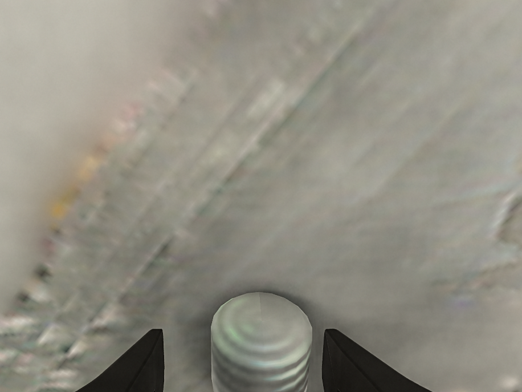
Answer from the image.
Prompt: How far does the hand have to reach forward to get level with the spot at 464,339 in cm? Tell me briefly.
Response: About 0.9 cm, forward only.

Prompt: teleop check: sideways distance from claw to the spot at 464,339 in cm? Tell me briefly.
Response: 6.0 cm right or so.

